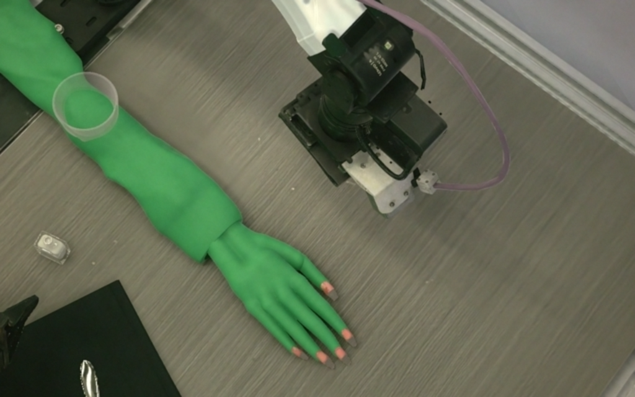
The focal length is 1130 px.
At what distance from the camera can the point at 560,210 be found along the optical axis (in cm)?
132.1

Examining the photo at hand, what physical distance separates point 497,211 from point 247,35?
1.214 feet

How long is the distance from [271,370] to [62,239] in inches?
11.02

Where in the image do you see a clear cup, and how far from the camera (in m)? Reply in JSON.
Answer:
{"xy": [85, 135], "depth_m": 1.259}

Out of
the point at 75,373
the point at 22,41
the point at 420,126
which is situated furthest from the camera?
the point at 22,41

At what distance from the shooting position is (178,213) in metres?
1.256

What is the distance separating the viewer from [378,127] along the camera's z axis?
1.062m

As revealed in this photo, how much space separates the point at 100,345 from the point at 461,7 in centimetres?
62.7

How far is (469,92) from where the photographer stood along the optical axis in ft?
4.488

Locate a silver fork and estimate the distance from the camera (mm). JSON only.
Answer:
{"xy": [87, 367], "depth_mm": 1226}

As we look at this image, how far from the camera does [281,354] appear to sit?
124.8 centimetres

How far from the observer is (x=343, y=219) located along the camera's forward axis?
51.38 inches

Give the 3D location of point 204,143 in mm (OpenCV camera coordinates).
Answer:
(-132, -64, 1329)

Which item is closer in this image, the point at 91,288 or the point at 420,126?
the point at 420,126

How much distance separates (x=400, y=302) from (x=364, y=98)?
0.343 m

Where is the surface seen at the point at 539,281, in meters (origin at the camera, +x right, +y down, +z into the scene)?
(0.253, 0.094, 1.291)

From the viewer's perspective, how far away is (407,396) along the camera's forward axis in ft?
4.064

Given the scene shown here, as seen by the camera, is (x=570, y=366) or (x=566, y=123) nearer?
(x=570, y=366)

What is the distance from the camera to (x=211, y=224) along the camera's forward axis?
1.253 meters

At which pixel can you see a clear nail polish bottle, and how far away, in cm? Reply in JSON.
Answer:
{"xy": [47, 248], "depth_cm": 124.3}
